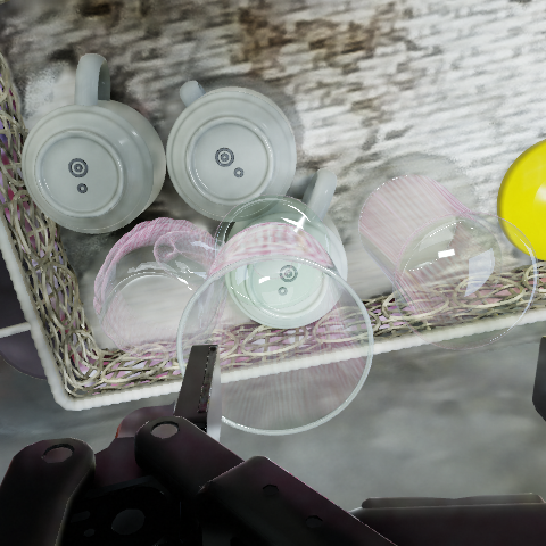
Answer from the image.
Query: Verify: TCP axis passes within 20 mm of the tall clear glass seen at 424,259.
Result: no
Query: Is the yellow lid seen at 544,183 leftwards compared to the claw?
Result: no
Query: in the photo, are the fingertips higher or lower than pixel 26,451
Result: In the photo, the fingertips appear higher than pixel 26,451.
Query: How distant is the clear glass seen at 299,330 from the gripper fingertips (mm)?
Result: The fingertips are 133 mm from the clear glass seen at 299,330.
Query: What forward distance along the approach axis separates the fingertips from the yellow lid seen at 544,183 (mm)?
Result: Estimated 223 mm.
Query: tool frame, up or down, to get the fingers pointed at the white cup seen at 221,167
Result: For pointing at the white cup seen at 221,167, the required vertical shift in gripper coordinates is up.
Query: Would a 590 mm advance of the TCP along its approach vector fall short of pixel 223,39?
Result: no
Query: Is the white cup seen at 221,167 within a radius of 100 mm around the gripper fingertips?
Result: no
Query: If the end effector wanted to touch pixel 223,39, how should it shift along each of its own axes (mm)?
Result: The fingertips will meet pixel 223,39 after a gripper-frame move of 54 mm left, 98 mm up and 242 mm forward.
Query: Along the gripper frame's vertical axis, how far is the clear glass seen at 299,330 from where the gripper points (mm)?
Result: The up/down offset of the clear glass seen at 299,330 from the tool axis, in the gripper frame, is 48 mm down.
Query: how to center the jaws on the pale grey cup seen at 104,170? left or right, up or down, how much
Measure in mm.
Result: You'd go 122 mm left and 25 mm up.
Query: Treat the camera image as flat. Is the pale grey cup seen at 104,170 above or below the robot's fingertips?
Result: In the camera image, the pale grey cup seen at 104,170 is above the robot's fingertips.
